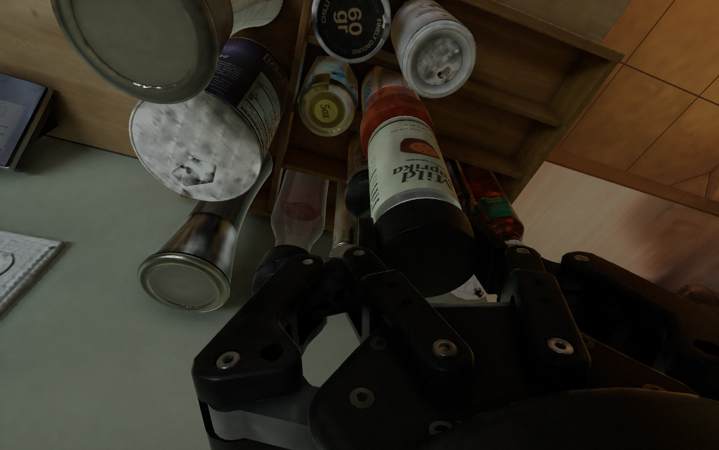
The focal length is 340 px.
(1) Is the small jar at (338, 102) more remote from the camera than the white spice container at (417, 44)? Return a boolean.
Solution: true
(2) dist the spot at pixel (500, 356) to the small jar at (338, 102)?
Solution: A string stretched from the spot at pixel (500, 356) to the small jar at (338, 102) would measure 239 millimeters.
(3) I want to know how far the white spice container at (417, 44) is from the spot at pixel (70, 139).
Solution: From the white spice container at (417, 44) to the spot at pixel (70, 139) it is 405 millimeters.
